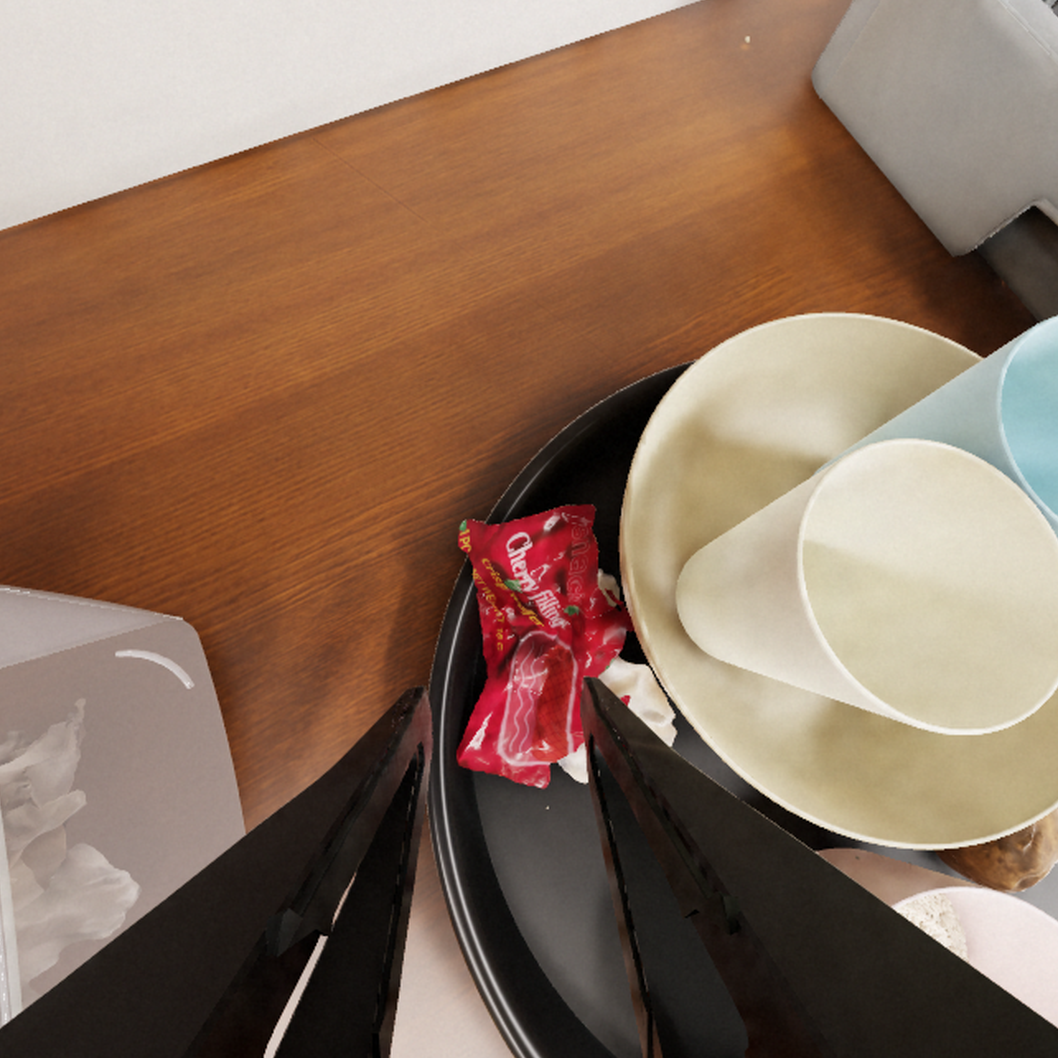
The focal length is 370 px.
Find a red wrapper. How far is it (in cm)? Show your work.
Pixel: (528, 678)
Endpoints: (544, 787), (546, 510)
Size in pixels = sqrt((546 - 544)**2 + (787 - 510)**2) = 277 px
Physical size ~ 11.7 cm
Depth = focal length * physical size / size in pixels = 370 * 11.7 / 277 = 15.6 cm
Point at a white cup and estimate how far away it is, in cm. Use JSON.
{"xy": [882, 594], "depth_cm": 13.7}
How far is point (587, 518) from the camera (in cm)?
14.2
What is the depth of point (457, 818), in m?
0.144
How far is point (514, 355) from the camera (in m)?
0.200
